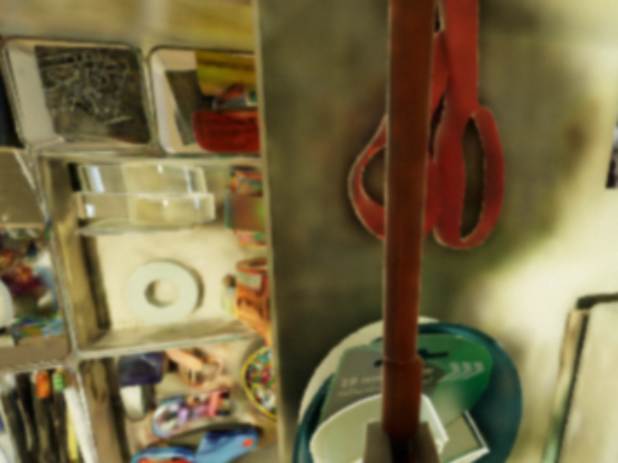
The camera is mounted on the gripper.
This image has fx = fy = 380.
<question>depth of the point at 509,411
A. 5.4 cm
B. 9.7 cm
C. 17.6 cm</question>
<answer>C. 17.6 cm</answer>
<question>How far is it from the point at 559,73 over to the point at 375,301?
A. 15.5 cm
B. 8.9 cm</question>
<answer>A. 15.5 cm</answer>
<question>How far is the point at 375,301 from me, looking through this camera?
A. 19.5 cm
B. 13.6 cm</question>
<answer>A. 19.5 cm</answer>
